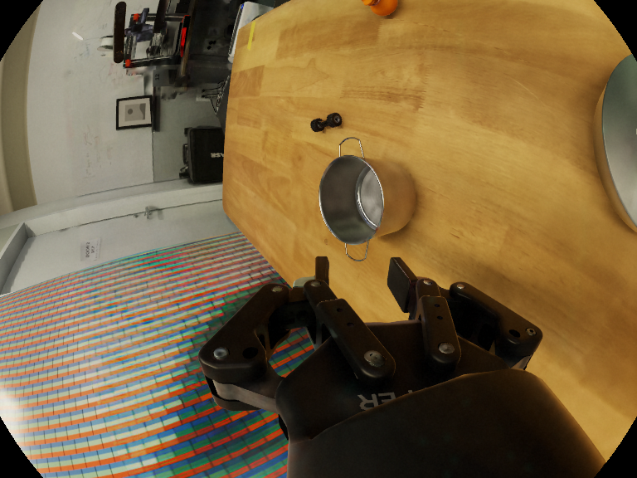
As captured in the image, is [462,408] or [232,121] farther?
[232,121]

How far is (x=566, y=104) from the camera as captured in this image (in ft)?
0.380

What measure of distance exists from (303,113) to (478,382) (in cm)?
43.1

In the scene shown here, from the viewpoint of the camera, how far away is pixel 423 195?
25.9cm

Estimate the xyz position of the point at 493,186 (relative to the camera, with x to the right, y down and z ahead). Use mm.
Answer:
(165, -50, 194)

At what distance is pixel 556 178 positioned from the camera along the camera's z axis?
0.143 metres

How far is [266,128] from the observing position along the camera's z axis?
0.493 metres

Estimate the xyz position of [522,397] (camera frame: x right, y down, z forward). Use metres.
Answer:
(0.036, 0.028, 0.027)

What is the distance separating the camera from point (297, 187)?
443mm

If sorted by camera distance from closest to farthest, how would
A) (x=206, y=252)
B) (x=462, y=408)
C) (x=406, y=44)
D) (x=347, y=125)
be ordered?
(x=462, y=408), (x=406, y=44), (x=347, y=125), (x=206, y=252)

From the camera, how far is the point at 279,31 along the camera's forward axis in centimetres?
39.3

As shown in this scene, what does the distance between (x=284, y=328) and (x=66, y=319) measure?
952 mm

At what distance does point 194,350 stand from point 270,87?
676 millimetres

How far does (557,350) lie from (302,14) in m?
0.618

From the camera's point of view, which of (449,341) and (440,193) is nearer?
(449,341)

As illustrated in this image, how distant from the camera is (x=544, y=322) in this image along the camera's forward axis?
164mm

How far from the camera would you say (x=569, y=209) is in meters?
0.137
